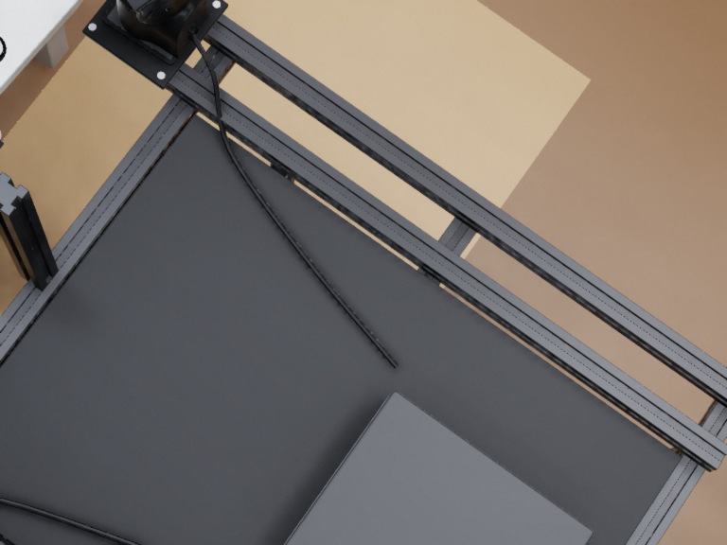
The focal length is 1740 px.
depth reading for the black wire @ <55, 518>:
1.84 m.
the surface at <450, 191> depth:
1.95 m.
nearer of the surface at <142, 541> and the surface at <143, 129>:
The surface at <142, 541>.
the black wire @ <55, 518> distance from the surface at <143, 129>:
1.12 m.
